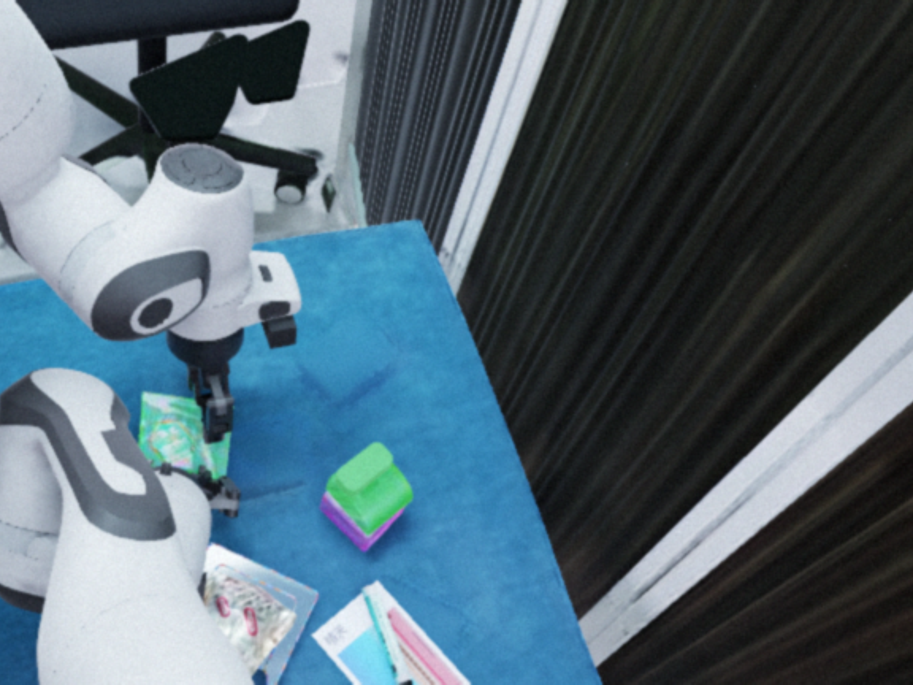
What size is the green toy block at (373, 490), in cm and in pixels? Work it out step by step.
Real size ≈ 7.1 cm
Opposite edges: (350, 461), (393, 515)
Apparent size = √((393 − 350)² + (515 − 461)²) = 69 px
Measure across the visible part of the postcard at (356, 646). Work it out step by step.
Real size ≈ 5.0 cm
Opposite edges: (331, 656), (378, 639)
Apparent size = √((378 − 331)² + (656 − 639)²) = 50 px
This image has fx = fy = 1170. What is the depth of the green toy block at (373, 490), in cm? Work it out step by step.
Depth = focal length × real size ÷ apparent size = 1170 × 7.1 ÷ 69 = 120.4 cm
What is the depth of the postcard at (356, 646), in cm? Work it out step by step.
Depth = focal length × real size ÷ apparent size = 1170 × 5.0 ÷ 50 = 117.0 cm
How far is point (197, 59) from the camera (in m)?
1.739
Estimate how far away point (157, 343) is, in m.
1.274
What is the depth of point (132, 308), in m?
0.933
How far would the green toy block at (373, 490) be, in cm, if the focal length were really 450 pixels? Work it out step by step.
Depth = focal length × real size ÷ apparent size = 450 × 7.1 ÷ 69 = 46.3 cm
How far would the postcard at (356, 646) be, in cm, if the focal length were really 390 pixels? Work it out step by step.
Depth = focal length × real size ÷ apparent size = 390 × 5.0 ÷ 50 = 39.0 cm
